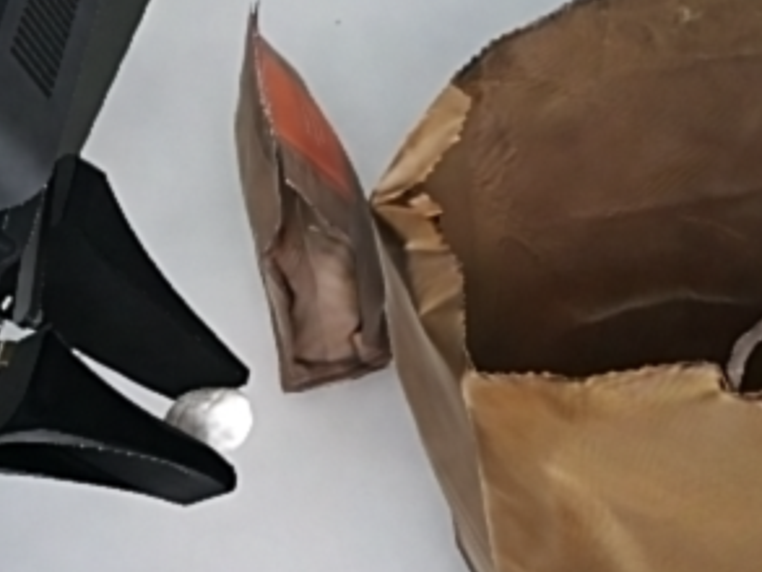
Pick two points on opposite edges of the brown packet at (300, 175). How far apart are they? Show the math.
Real size ≈ 17.7 cm
Endpoints: (276, 52), (342, 381)
Apparent size = sqrt((342 - 276)^2 + (381 - 52)^2) = 336 px
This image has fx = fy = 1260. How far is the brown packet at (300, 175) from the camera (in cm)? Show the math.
Depth = focal length * real size / apparent size = 1260 * 17.7 / 336 = 66.4 cm
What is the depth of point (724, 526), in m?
0.365
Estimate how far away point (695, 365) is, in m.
0.321
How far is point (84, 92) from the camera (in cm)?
219.8
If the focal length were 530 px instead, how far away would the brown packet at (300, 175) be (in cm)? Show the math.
Depth = focal length * real size / apparent size = 530 * 17.7 / 336 = 27.9 cm
